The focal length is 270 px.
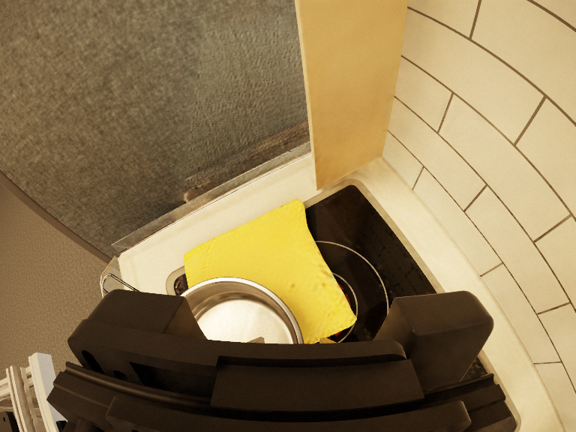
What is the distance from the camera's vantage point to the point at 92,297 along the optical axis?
0.938m

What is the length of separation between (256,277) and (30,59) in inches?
12.59

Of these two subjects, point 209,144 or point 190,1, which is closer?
point 190,1

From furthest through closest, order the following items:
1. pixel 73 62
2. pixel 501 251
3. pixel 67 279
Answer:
pixel 67 279
pixel 73 62
pixel 501 251

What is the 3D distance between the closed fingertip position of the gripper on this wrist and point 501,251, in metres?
0.157

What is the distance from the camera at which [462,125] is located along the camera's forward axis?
0.140 m

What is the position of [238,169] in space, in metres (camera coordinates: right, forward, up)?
(-0.080, 0.435, 0.075)

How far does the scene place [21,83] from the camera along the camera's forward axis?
0.541 ft

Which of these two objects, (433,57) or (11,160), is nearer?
(433,57)

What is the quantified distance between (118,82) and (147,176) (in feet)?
0.485

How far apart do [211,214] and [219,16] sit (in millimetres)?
220

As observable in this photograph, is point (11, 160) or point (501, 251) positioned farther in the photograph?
point (11, 160)

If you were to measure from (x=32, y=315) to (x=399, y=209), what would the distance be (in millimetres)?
1680

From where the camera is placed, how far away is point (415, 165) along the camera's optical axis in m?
0.209

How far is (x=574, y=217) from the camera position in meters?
0.085

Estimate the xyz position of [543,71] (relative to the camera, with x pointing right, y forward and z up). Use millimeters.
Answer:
(115, 71, 65)

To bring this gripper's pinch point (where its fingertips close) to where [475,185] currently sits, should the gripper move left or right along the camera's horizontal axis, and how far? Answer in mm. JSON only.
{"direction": "right", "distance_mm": 124}

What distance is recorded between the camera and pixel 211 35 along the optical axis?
253mm

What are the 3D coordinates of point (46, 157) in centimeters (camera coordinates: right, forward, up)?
(-30.2, 24.1, 7.3)

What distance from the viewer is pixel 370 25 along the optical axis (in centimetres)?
12.4

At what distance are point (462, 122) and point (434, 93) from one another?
0.027 meters

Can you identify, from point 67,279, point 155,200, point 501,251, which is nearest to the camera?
point 501,251

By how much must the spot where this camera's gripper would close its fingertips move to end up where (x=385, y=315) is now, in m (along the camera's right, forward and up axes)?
(0.068, 0.032, 0.003)

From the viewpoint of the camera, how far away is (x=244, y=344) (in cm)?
3.8

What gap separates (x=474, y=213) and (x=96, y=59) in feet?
1.234

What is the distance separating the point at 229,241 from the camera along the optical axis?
216 mm

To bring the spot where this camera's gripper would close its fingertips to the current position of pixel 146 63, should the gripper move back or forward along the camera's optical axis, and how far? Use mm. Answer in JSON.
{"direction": "forward", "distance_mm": 92}
